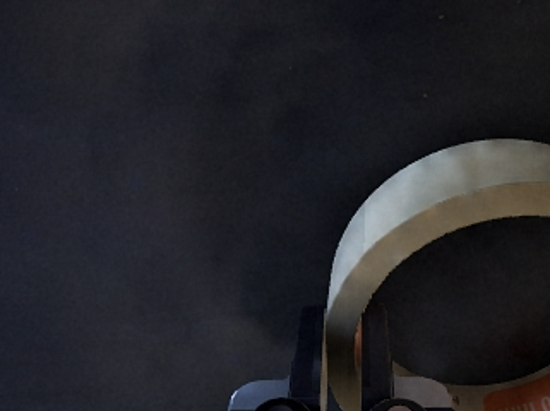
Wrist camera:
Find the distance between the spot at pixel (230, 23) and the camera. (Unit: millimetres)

146 millimetres

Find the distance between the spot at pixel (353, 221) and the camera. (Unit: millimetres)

156 millimetres

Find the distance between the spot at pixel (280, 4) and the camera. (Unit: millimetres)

142 millimetres

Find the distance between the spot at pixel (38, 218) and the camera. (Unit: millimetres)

174 millimetres

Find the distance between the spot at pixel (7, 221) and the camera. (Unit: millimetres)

176 millimetres

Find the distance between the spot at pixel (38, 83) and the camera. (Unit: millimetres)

158 millimetres

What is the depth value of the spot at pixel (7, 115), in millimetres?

163 millimetres

